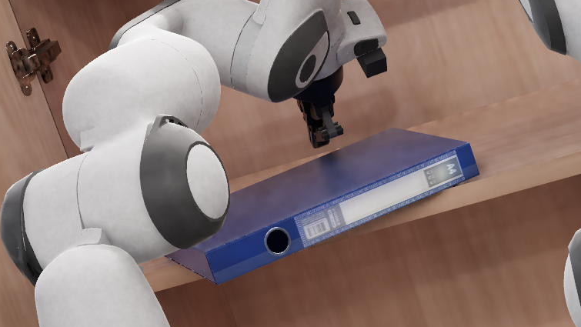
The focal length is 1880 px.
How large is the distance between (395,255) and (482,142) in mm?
324

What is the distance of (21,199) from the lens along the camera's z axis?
1.679 m

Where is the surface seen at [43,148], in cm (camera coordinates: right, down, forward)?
(-27.3, -1.6, 207.4)

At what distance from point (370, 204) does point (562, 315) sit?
0.544 metres

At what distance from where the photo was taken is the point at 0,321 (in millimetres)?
1942

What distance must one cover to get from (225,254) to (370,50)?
12.25 inches

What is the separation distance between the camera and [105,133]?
168.7 centimetres

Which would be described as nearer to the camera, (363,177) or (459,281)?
(363,177)

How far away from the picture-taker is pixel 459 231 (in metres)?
2.471

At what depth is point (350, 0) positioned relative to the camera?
84.57 inches

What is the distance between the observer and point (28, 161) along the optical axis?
2045 mm

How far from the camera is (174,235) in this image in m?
1.623

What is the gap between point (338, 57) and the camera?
2105 mm

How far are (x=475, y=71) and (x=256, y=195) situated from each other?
0.401 m

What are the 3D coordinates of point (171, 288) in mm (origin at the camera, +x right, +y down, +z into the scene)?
(-149, 157, 2348)

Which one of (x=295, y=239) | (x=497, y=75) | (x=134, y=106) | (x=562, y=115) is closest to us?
(x=134, y=106)

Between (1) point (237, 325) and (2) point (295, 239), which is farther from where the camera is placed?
(1) point (237, 325)
